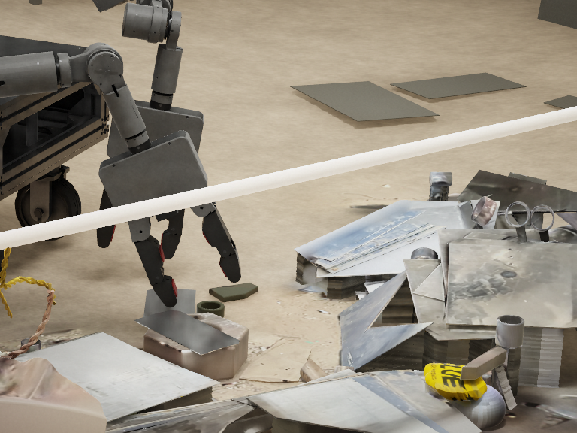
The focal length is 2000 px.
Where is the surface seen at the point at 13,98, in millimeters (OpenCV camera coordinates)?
(-515, -220, 3731)

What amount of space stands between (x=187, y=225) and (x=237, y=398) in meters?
1.036

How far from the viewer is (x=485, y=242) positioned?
3.820 m

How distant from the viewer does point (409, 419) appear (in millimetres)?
3274

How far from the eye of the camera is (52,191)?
4.132 meters

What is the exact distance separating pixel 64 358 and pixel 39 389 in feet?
1.891

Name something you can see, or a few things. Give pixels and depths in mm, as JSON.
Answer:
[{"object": "tube", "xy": [434, 177], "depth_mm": 4183}, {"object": "chunky beige-brown block", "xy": [177, 355], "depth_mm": 3520}, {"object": "large metal panel", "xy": [479, 216], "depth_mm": 3997}, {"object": "light grey sheet", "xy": [299, 406], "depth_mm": 3311}]

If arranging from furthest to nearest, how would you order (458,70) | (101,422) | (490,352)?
(458,70), (490,352), (101,422)

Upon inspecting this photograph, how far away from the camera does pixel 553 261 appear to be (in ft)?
12.330

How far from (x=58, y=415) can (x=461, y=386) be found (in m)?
0.808

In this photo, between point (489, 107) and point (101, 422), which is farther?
point (489, 107)

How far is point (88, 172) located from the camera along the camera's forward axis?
466.5 cm

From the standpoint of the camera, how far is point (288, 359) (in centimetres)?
364.6

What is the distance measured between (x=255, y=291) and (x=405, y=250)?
12.31 inches

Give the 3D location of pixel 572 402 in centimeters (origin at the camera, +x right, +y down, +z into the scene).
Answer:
(50.2, 32.9, 352.8)

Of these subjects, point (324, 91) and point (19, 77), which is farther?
point (324, 91)

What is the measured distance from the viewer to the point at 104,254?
13.588 ft

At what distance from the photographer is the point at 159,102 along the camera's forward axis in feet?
12.660
